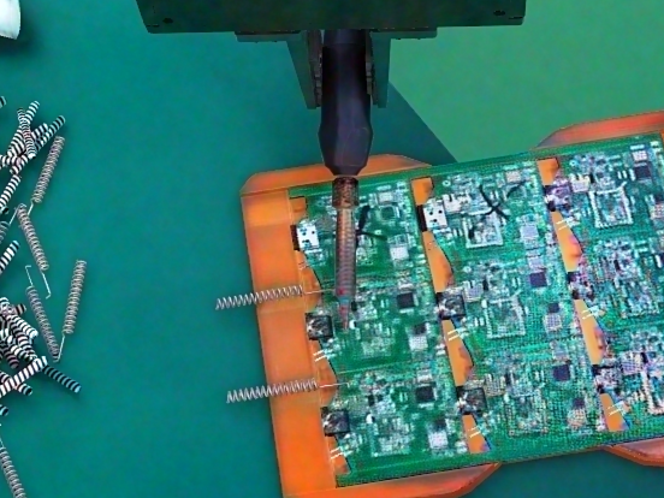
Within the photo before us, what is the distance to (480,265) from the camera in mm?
817

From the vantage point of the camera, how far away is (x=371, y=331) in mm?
801

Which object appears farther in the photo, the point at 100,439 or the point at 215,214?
the point at 215,214

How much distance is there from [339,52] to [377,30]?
0.07 m

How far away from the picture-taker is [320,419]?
777mm

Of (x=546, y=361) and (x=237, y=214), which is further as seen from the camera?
(x=237, y=214)

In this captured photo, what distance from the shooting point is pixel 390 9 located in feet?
2.25

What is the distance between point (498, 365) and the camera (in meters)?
0.79

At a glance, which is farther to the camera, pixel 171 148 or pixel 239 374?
pixel 171 148

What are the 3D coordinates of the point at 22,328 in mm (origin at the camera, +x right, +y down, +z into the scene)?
(-142, 37, 808)

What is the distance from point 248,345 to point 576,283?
0.498ft

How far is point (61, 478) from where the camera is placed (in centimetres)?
77.6

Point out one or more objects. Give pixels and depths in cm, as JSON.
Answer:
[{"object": "dark soldering iron", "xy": [353, 132], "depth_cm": 77.2}]

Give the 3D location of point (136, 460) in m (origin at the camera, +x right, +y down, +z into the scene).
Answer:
(-0.086, 0.093, 0.779)

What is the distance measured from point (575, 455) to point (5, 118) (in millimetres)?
334

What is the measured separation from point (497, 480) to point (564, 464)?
0.03 metres

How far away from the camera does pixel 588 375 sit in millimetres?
782

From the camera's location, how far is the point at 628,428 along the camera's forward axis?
768 mm
